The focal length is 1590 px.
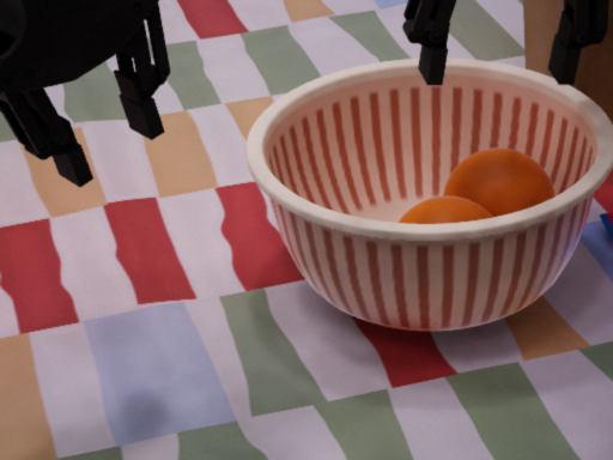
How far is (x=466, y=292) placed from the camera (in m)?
0.782

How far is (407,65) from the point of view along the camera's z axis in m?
0.905

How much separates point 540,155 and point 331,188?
119 mm

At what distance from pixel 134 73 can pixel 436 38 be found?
0.147 m

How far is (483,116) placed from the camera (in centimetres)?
90.8

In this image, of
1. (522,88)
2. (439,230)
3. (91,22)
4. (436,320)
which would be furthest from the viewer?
(522,88)

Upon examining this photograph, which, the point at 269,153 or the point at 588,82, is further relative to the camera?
the point at 588,82

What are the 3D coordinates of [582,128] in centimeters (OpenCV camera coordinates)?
(14.8, -5.4, 85.1)

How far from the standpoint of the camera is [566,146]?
0.869 metres

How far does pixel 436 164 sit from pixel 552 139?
75 mm

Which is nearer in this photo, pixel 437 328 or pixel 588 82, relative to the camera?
pixel 437 328

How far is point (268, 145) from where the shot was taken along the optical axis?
847 millimetres

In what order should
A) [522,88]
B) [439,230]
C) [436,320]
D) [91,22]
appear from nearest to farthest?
[91,22] → [439,230] → [436,320] → [522,88]

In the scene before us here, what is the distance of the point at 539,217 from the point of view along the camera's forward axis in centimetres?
75.7

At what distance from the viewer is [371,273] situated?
30.75 inches

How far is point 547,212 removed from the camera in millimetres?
759

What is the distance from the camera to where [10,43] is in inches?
27.40

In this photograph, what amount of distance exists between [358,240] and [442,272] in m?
0.044

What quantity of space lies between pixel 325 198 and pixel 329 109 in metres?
0.050

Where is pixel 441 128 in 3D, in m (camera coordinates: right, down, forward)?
(0.078, -0.058, 0.918)

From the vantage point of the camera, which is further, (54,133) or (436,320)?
(436,320)

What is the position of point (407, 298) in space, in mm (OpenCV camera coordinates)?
(50, 34, 786)
